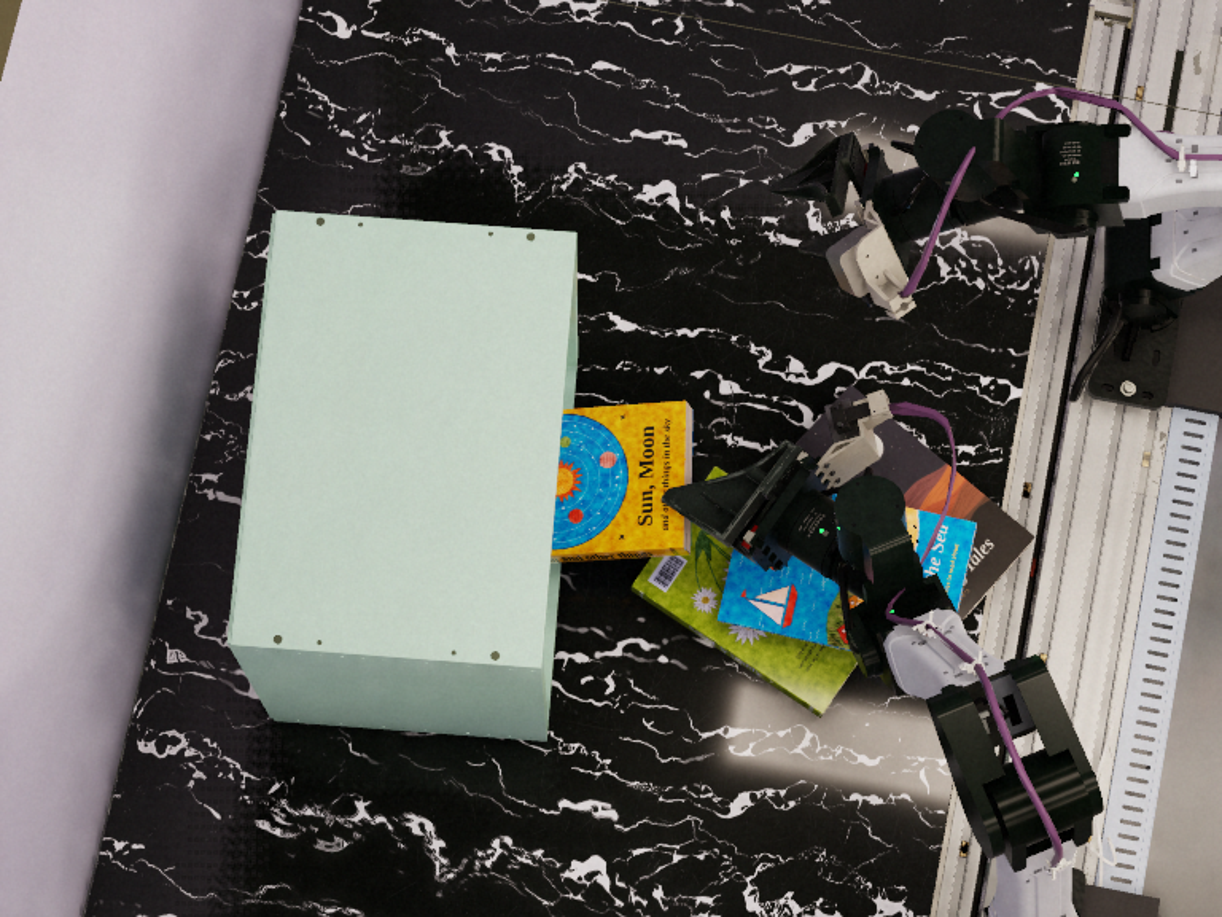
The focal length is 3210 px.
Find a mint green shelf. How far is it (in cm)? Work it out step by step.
Position in the image: (344, 460)
Edges: (246, 462), (556, 487)
Size in pixels = √((556 - 246)² + (487 - 462)²) = 311 px
Physical size ≈ 23.9 cm
Depth = focal length × physical size / size in pixels = 3210 × 23.9 / 311 = 246.7 cm
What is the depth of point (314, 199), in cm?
288.1
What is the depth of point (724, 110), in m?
2.905
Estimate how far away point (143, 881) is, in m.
2.732
